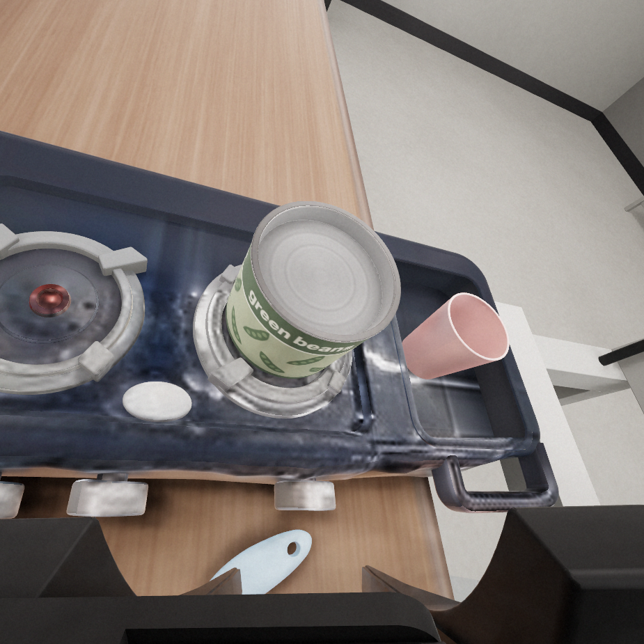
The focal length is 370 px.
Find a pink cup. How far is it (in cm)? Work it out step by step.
Pixel: (475, 344)
Endpoints: (444, 303), (463, 370)
Apparent size = √((463 - 444)² + (370 - 303)²) = 70 px
True size ≈ 4.1 cm
Distance from the camera = focal length · true size / apparent size = 370 · 4.1 / 70 = 21.7 cm
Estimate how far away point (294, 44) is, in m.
0.45
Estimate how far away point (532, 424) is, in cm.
22.3
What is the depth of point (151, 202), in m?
0.20
